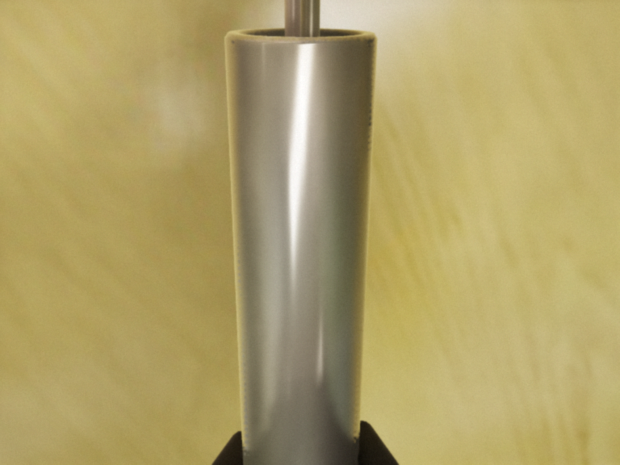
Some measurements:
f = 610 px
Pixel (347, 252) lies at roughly 0.074 m from the camera.
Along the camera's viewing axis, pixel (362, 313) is 0.081 m out.
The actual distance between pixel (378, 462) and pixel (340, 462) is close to 0.006 m.
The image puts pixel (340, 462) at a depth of 0.086 m.
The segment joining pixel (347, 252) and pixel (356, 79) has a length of 0.021 m.
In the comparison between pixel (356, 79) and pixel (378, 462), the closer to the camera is pixel (356, 79).
